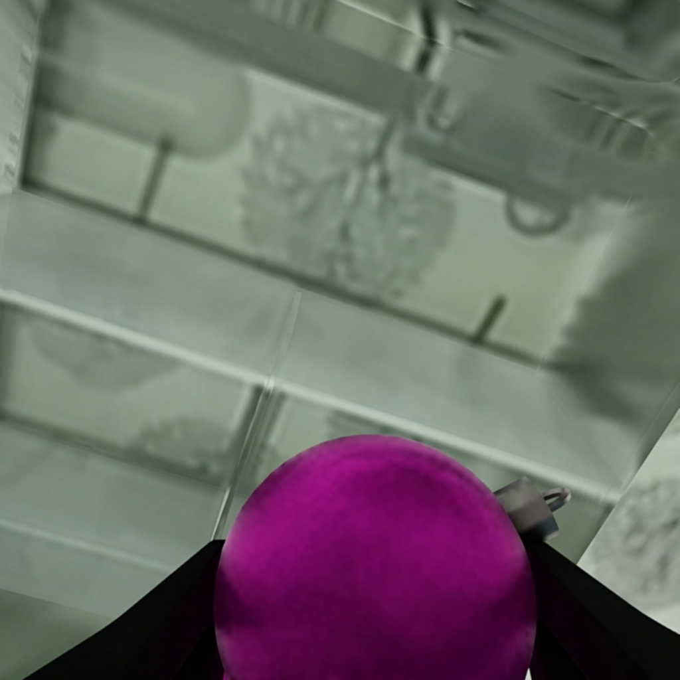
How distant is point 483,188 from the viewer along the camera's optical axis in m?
0.137

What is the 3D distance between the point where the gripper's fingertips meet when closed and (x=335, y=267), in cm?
6.9

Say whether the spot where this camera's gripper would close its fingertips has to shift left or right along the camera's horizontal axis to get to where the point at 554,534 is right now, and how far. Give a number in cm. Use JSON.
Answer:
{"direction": "right", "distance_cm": 3.1}

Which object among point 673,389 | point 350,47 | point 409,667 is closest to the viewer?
point 409,667

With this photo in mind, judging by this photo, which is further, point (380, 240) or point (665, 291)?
point (380, 240)

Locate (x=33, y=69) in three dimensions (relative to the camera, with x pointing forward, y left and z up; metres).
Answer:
(0.128, 0.067, 0.060)

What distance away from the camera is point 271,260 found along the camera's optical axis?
5.65 inches

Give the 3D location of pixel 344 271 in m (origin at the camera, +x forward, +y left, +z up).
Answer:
(0.144, -0.001, 0.017)

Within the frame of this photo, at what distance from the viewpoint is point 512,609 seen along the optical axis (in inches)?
3.35

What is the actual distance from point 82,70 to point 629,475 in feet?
0.467

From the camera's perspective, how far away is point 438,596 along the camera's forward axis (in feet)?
0.260

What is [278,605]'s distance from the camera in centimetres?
8.2

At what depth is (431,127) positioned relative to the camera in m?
0.132

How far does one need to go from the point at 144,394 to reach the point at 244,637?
0.087m

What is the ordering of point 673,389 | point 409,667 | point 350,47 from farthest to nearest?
point 350,47, point 673,389, point 409,667

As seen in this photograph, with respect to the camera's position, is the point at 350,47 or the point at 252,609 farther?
the point at 350,47

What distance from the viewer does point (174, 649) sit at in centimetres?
8.1

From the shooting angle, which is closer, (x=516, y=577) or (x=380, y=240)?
(x=516, y=577)

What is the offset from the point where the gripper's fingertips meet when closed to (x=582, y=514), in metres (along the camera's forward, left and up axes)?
(0.006, -0.043, 0.007)

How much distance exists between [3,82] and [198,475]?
10.7 cm

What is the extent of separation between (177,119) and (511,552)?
11.2 cm

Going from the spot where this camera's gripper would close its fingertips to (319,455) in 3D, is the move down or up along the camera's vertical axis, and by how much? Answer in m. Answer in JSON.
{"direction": "up", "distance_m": 0.023}

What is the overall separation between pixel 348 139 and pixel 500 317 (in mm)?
58

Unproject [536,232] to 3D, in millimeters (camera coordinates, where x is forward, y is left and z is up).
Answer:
(140, -47, 26)

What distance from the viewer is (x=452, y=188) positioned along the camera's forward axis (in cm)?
13.7

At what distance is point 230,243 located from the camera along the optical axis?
14.2 cm

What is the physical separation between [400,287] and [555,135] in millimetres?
49
